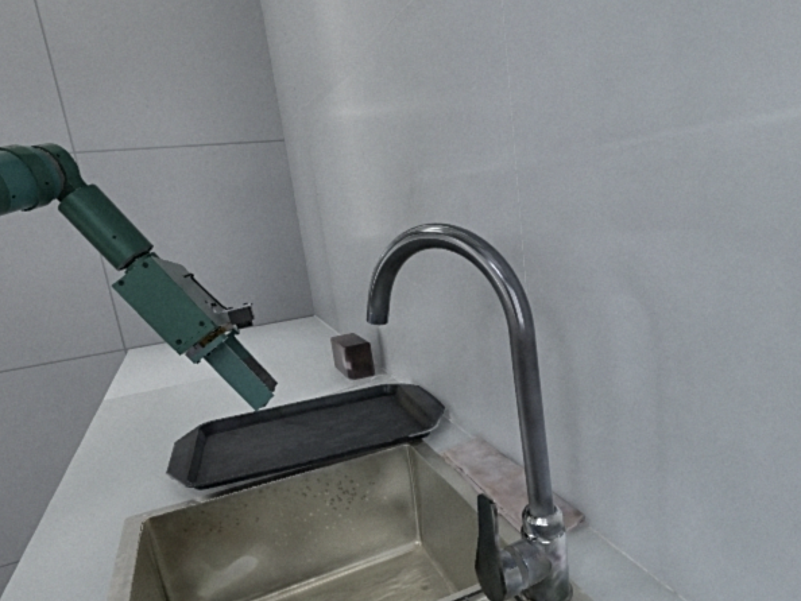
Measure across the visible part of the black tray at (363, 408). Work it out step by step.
Real size ≈ 43.2 cm
Edge pixels: (168, 464), (439, 401)
Size in the image = sqrt((439 - 168)^2 + (464 - 401)^2) = 278 px
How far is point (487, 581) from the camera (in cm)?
50.7
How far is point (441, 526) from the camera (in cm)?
84.0
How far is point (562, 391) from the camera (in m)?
0.644
